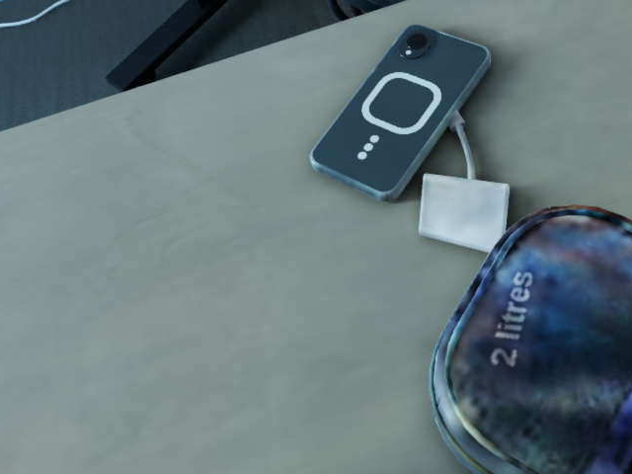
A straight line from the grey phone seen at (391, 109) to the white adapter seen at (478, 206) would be 10 centimetres long.
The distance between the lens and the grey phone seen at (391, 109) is 54 centimetres.
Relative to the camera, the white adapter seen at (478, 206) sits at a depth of 49 centimetres.
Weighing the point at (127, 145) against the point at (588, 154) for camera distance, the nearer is the point at (588, 154).
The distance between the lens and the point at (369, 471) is 43 centimetres.
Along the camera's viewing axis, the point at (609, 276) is 41 centimetres out.
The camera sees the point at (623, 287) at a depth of 41 centimetres.
